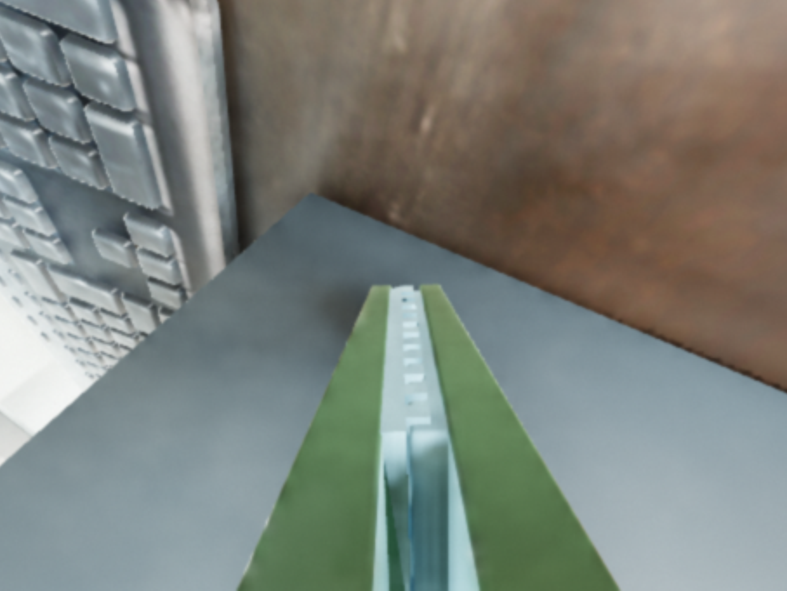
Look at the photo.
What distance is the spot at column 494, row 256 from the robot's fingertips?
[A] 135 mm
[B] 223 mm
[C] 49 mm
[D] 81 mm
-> C
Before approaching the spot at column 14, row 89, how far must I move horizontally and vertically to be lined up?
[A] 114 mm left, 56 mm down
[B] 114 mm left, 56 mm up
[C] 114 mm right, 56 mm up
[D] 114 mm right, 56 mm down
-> B
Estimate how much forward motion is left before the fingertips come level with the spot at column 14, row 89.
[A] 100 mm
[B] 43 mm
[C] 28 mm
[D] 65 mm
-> D
